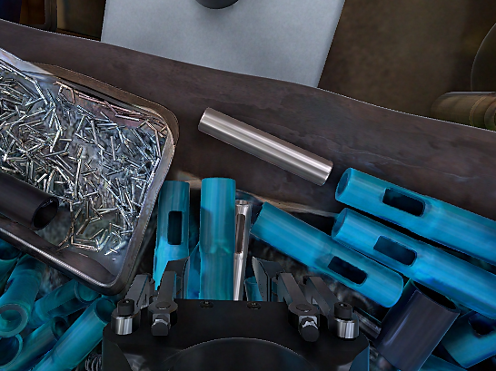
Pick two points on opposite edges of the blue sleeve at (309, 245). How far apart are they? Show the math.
Actual size: about 11.8 cm
Edges: (256, 216), (400, 295)
Size in the image = sqrt((400 - 256)^2 + (295 - 216)^2) = 164 px
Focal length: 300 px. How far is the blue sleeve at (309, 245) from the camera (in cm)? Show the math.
Depth = focal length * actual size / size in the image = 300 * 11.8 / 164 = 21.6 cm
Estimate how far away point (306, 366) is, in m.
0.082
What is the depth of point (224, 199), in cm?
24.6
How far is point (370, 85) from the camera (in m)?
0.776
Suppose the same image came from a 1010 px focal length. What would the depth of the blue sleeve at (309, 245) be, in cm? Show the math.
Depth = focal length * actual size / size in the image = 1010 * 11.8 / 164 = 72.7 cm
